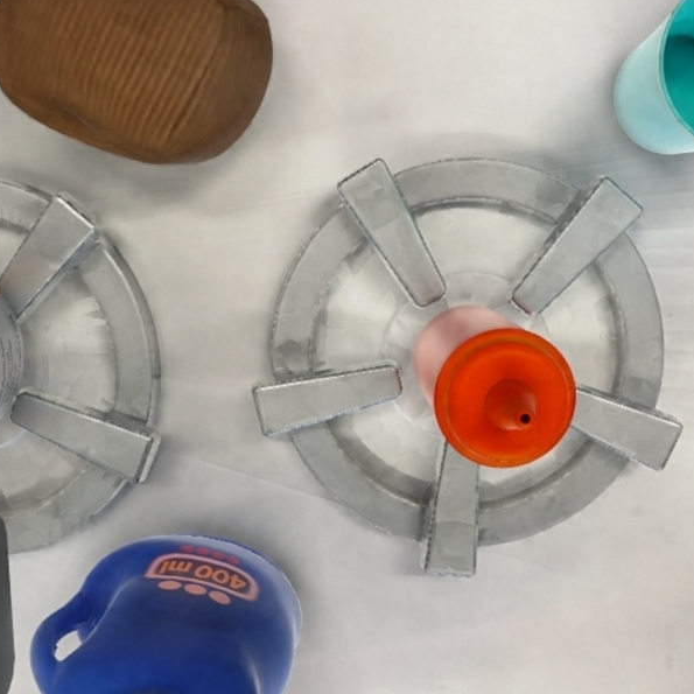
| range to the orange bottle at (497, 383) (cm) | 24 |
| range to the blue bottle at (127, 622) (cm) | 27 |
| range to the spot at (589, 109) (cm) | 33 |
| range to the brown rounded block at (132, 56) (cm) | 26 |
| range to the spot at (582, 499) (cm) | 34 |
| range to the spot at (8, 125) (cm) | 34 |
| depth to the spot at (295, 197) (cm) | 34 |
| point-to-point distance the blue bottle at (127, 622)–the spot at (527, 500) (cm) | 14 |
